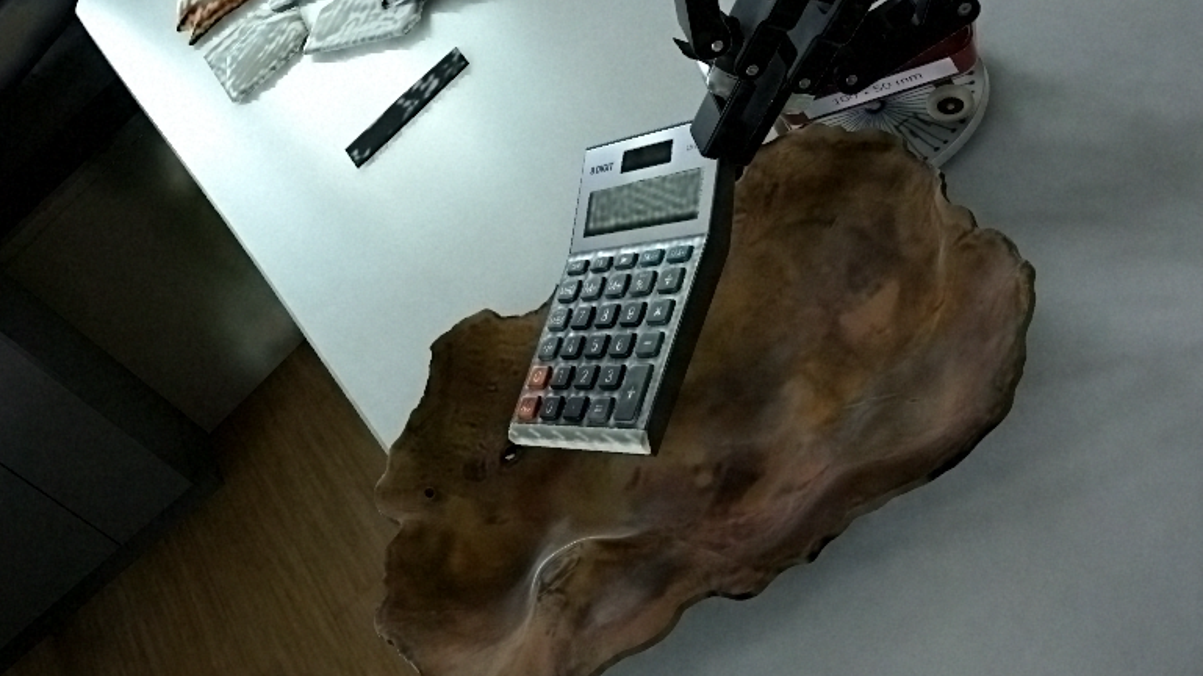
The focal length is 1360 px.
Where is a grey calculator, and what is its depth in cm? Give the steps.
Position in the image: (648, 313)
Edges: (588, 451), (678, 122)
Apparent size = √((678 - 588)² + (451 - 122)²) = 341 px
Physical size ≈ 14.5 cm
Distance = focal length × physical size / apparent size = 1360 × 14.5 / 341 = 57.8 cm
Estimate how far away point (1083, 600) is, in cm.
48.6
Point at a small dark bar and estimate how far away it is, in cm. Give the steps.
Position in the image: (416, 97)
Edges: (351, 159), (461, 54)
Apparent size = √((461 - 351)² + (159 - 54)²) = 152 px
Physical size ≈ 10.7 cm
Distance = focal length × physical size / apparent size = 1360 × 10.7 / 152 = 95.7 cm
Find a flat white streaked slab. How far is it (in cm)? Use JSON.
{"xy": [355, 27], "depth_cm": 107.4}
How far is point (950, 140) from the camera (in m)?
0.640
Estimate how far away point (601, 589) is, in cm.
56.2
